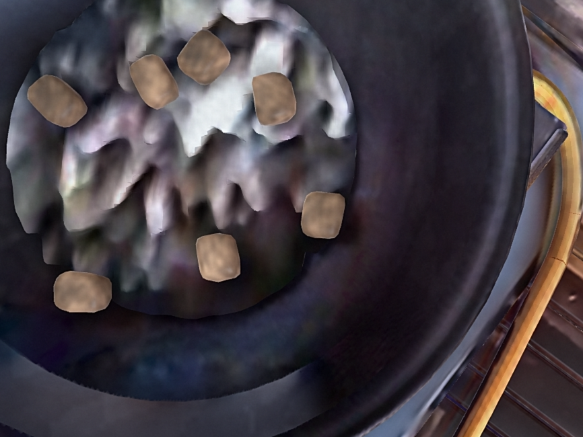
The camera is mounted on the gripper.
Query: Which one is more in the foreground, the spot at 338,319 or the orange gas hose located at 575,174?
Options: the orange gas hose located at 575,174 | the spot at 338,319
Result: the spot at 338,319
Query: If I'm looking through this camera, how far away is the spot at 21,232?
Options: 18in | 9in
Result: 9in
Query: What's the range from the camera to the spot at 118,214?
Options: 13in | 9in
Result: 9in
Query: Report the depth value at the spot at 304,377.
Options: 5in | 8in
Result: 8in
